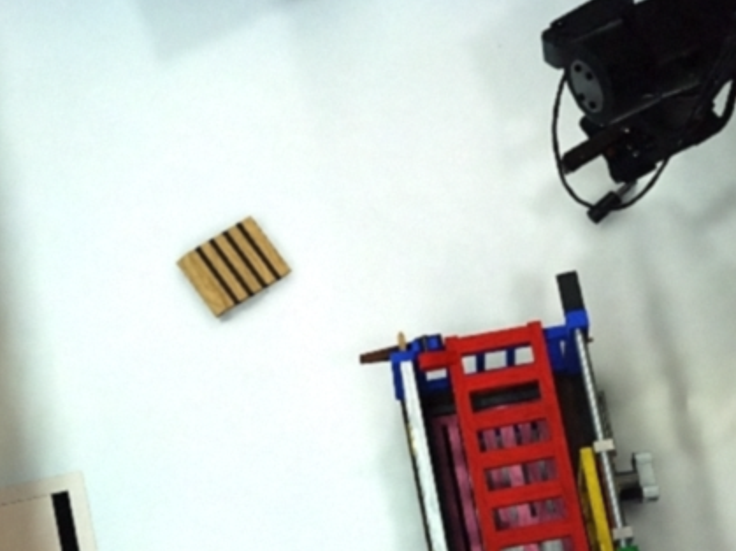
> How far does the camera sit from the roof at pixel <538, 532>?
a) 3.28 metres
b) 1.89 metres
b
> From where this photo was taken, how far away is the panel at pixel <585, 476>?
a) 1.08 metres
b) 1.91 metres
b
> So how far away from us is point <698, 479> in this picture?
a) 2.02 metres
b) 0.49 metres
c) 4.11 metres
d) 1.00 metres
a
> Compute the depth of point <197, 486> in camera coordinates.
a) 2.04 metres
b) 3.16 metres
a
> Depth reading at point <413, 269>?
a) 3.92 metres
b) 2.10 metres
b
> Give an estimate of the distance between the panel at pixel <585, 476> and point <197, 486>.
a) 0.31 metres
b) 0.12 metres
c) 0.50 metres
d) 0.19 metres
a
> How far into the scene is point <88, 457>, counting from the camera?
a) 5.06 metres
b) 1.31 metres
c) 2.05 metres
d) 3.22 metres
c
